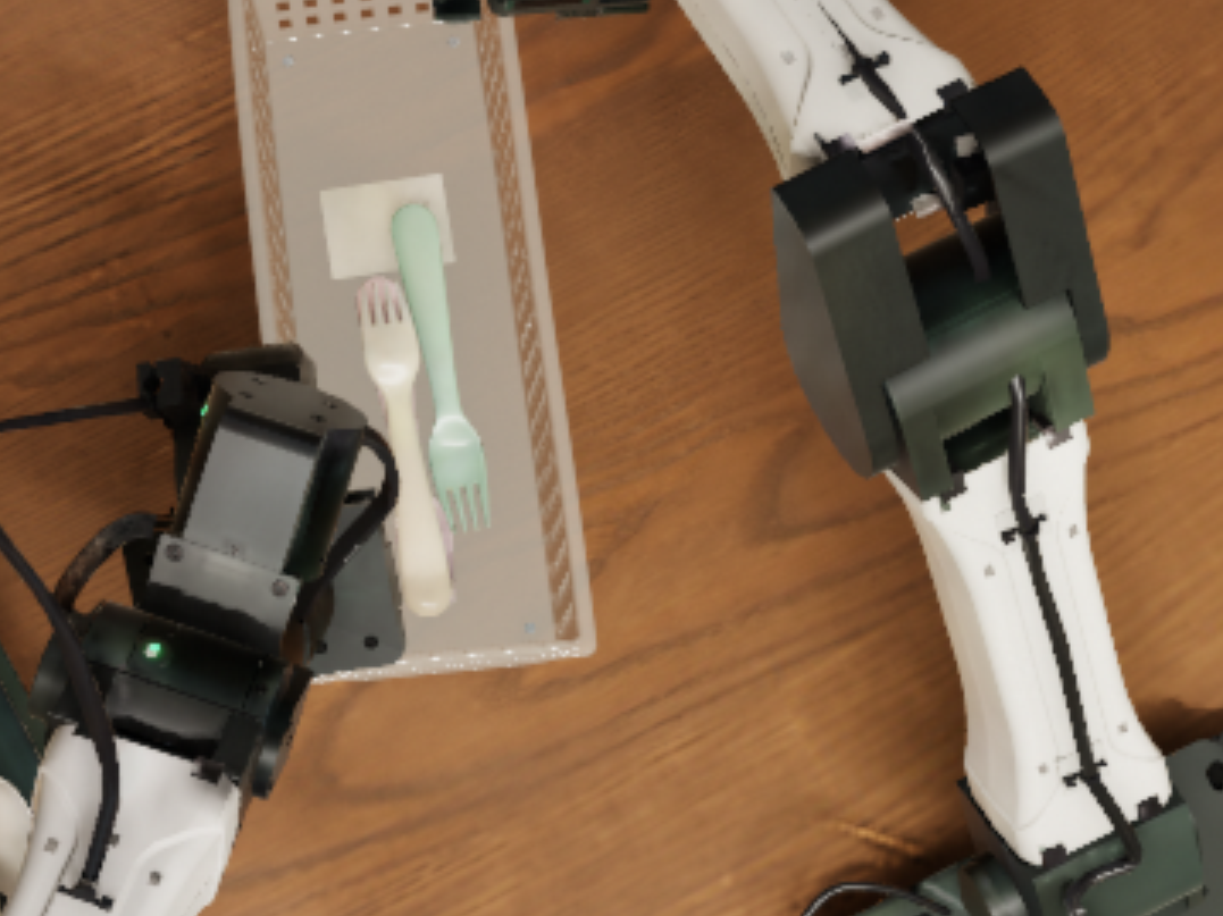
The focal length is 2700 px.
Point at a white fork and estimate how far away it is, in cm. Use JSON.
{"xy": [434, 597], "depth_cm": 121.7}
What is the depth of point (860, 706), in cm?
122.1
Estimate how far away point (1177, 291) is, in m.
1.265
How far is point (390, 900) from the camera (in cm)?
120.8
